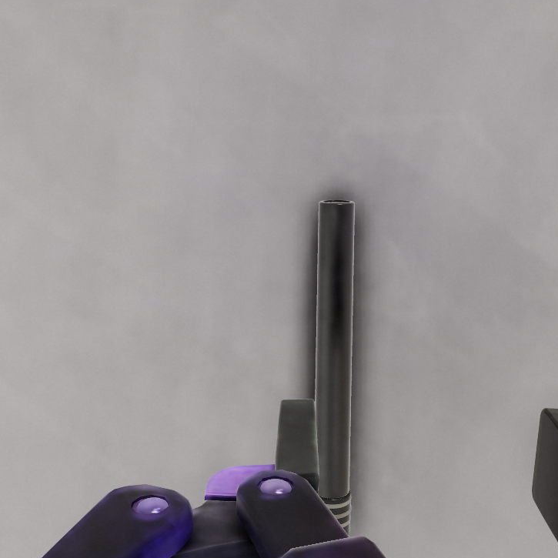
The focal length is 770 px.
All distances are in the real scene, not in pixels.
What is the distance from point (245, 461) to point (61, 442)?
0.05m

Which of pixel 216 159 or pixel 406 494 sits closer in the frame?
pixel 216 159

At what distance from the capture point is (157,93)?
0.659ft

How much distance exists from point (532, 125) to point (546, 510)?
3.97 inches

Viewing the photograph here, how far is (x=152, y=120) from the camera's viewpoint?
202 millimetres

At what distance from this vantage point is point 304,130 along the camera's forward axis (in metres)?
0.20

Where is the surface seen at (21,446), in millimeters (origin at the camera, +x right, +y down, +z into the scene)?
(-74, 48, 222)

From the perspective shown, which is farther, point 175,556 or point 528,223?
point 528,223

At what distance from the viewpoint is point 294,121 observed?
0.20m

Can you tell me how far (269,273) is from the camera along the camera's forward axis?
0.21 metres

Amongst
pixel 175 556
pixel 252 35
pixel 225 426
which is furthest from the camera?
pixel 225 426

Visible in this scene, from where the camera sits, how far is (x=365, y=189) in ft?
0.68

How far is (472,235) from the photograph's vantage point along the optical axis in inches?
8.22

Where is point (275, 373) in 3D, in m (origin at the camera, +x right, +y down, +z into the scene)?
(-0.001, 0.027, 0.217)

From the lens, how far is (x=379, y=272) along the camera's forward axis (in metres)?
0.21

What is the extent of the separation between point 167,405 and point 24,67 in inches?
3.88

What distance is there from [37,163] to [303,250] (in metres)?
0.07
